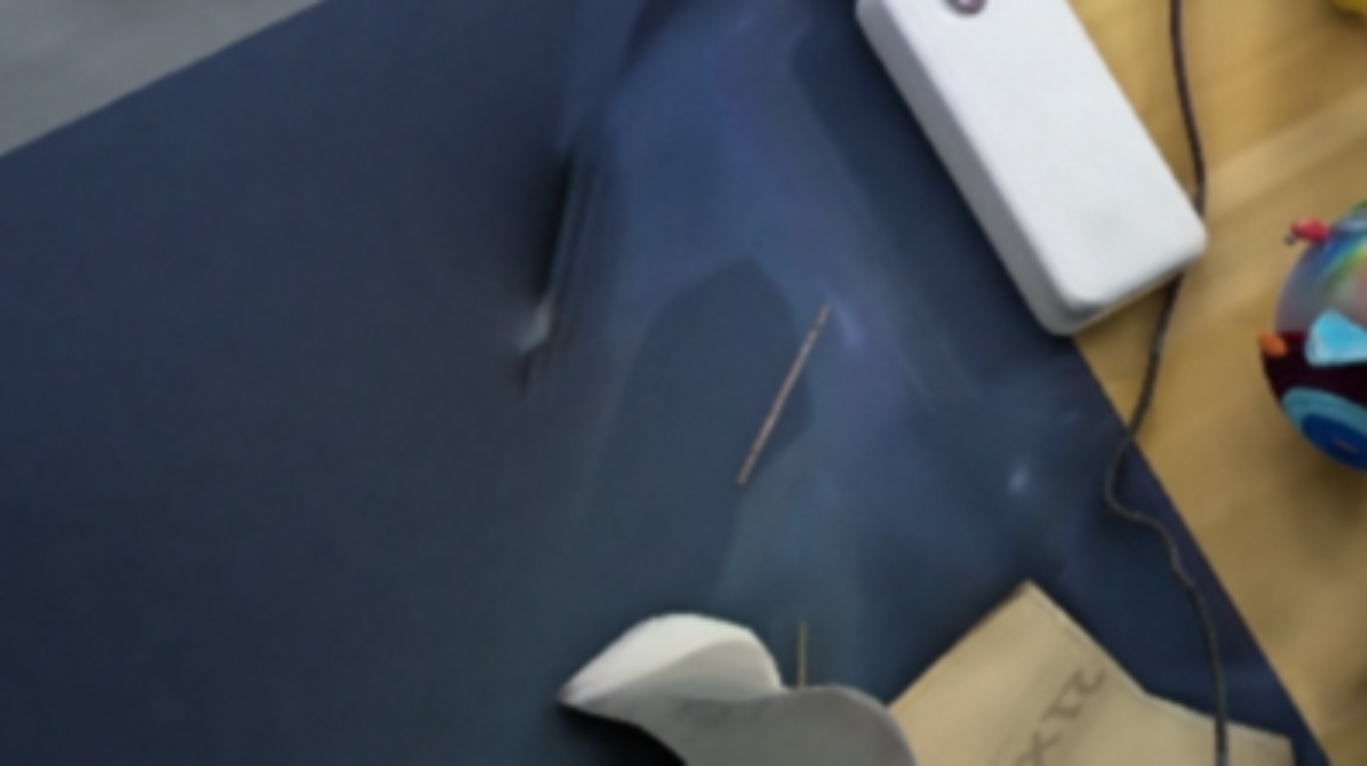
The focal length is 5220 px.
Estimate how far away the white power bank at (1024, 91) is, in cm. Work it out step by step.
True span: about 7.1 cm
Opposite edges: (935, 145), (1093, 50)
Span in pixels = sqrt((1093 - 935)^2 + (145 - 50)^2) = 184 px
Depth = focal length * true span / span in pixels = 5220 * 7.1 / 184 = 201.4 cm
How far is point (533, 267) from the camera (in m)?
1.898
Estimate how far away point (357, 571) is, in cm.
183.9
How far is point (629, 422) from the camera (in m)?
1.886
